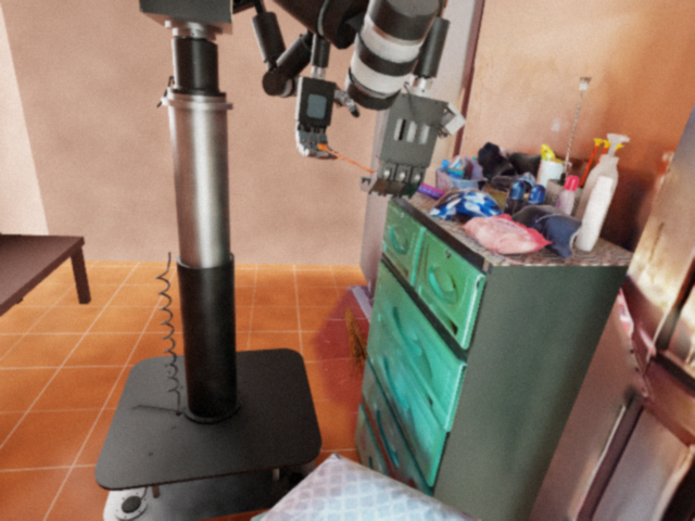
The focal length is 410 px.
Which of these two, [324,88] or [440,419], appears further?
[324,88]

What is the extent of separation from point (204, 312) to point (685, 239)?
3.562 ft

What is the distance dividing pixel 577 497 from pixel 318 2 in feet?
3.53

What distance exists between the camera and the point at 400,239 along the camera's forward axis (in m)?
1.23

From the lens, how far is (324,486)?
84.5 cm

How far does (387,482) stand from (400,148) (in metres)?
0.70

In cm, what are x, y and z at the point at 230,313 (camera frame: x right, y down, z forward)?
(-34.5, 15.5, 121.5)

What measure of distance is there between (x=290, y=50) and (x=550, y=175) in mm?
800

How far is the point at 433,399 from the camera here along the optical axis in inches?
40.29

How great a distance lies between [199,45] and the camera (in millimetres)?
921

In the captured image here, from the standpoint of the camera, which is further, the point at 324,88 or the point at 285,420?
the point at 285,420

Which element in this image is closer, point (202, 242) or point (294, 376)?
point (202, 242)

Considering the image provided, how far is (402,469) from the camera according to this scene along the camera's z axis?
122.3 centimetres

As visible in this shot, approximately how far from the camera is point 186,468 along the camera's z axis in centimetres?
114.9

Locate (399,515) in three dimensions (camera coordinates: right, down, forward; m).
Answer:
(0.101, 0.498, 0.805)

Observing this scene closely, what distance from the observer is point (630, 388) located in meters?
0.78

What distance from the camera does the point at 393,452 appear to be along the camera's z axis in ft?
4.38
